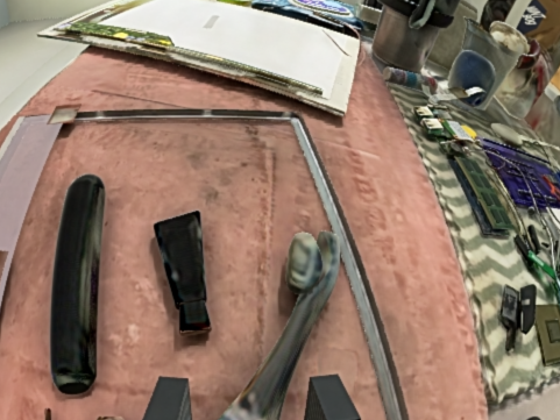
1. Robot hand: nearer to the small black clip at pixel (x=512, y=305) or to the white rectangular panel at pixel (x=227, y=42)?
It's the small black clip.
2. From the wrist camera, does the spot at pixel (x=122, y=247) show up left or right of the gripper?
Left, as far as I can tell.
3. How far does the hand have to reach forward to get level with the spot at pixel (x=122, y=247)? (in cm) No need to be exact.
About 6cm, forward only.
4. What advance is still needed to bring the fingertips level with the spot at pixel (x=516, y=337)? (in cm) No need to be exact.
3cm or so.
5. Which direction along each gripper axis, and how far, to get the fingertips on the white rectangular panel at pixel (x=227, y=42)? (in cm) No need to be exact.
Move the gripper 1cm left, 19cm up and 20cm forward.
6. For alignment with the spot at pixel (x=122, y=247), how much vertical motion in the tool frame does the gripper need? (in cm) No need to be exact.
3cm up in the tool frame.
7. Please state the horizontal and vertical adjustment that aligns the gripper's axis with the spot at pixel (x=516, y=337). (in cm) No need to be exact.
To line the gripper up with the spot at pixel (x=516, y=337) in its own frame, it should move 14cm right and 2cm down.
